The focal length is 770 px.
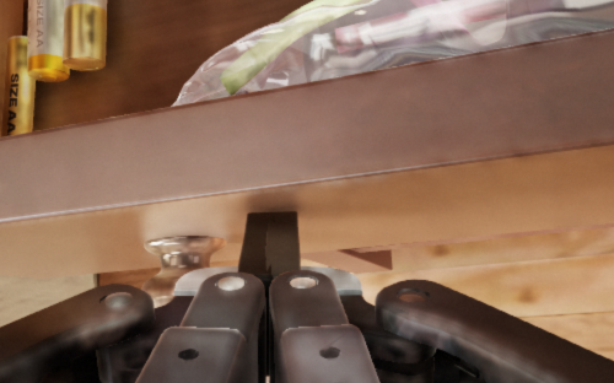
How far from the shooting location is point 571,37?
13.4 cm

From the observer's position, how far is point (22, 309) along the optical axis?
73.7 cm

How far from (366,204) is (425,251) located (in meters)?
0.62

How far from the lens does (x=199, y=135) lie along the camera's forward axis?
15.7 cm

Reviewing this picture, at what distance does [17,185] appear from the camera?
0.17m

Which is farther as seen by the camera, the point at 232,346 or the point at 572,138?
the point at 572,138

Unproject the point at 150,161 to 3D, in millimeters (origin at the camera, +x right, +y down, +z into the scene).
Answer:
(-33, -6, 160)

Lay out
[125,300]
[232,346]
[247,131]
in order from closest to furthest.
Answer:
[232,346]
[125,300]
[247,131]

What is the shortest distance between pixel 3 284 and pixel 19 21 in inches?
19.51

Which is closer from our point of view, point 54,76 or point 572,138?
point 572,138

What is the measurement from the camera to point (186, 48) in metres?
0.25

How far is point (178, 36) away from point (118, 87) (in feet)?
0.09

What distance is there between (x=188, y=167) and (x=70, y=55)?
11.6 centimetres

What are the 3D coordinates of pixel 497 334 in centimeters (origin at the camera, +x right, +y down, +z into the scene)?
(2.9, 2.2, 11.9)

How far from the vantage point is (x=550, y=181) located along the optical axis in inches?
6.20

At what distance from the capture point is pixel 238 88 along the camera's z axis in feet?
0.62

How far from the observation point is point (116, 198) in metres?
0.16
